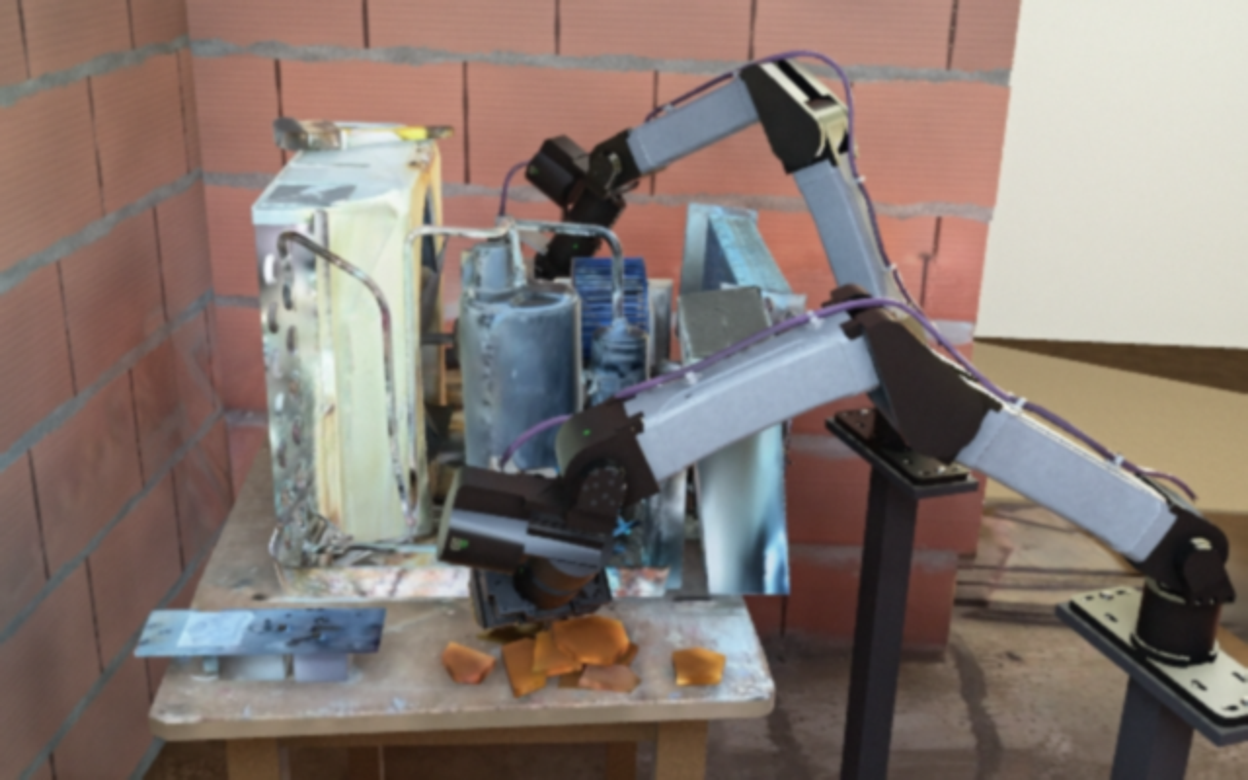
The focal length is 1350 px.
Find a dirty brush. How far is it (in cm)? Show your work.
Pixel: (318, 137)
Opposite edges: (273, 134), (454, 134)
Apparent size = 454 − 273 = 181 px
Actual size ≈ 19.0 cm
Distance = focal length × actual size / apparent size = 1350 × 19.0 / 181 = 141.7 cm
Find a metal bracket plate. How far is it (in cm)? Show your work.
Pixel: (281, 634)
Opposite edges: (138, 645), (380, 645)
Apparent size = 380 − 138 = 242 px
Actual size ≈ 19.3 cm
Distance = focal length × actual size / apparent size = 1350 × 19.3 / 242 = 107.7 cm
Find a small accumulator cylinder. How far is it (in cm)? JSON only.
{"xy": [603, 369], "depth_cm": 122.5}
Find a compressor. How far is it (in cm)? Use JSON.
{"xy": [519, 326], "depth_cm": 118.2}
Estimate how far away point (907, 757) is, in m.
2.153
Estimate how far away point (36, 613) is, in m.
1.709
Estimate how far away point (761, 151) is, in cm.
209.7
